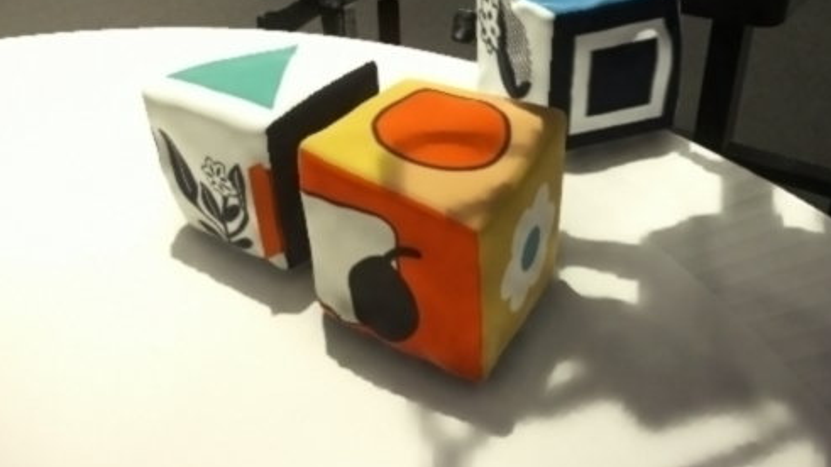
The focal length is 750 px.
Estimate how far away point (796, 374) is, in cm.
26.3
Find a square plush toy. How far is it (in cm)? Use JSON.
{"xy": [564, 48], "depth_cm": 36.8}
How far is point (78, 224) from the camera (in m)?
0.384
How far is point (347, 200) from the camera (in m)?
0.262
